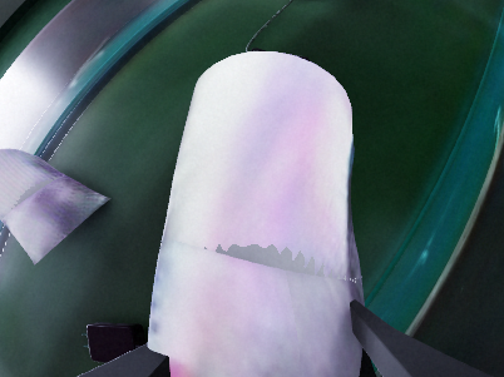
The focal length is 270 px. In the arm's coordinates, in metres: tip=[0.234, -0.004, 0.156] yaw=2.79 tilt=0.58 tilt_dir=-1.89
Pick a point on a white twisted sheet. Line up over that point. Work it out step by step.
White twisted sheet: at (24, 183)
Spot straight below the gripper: (285, 288)
Gap right in the picture: about -0.280 m
Gap up in the picture: about 0.086 m
Picture right, in the arm's axes = (cos(yaw), sin(yaw)) = (cos(2.79), sin(2.79)) = (-0.939, 0.344)
Picture up, in the arm's axes = (-sin(yaw), cos(yaw)) = (-0.344, -0.939)
Move = gap right * picture right + gap up * picture up = -0.280 * (-0.939, 0.344) + 0.086 * (-0.344, -0.939) = (0.233, -0.177) m
New position = tip + move = (0.234, -0.004) + (0.233, -0.177) = (0.467, -0.181) m
Distance to move = sqrt(0.233^2 + (-0.177)^2) = 0.293 m
Lined up to begin with (within 0.02 m)? 0.293 >= 0.02, so no
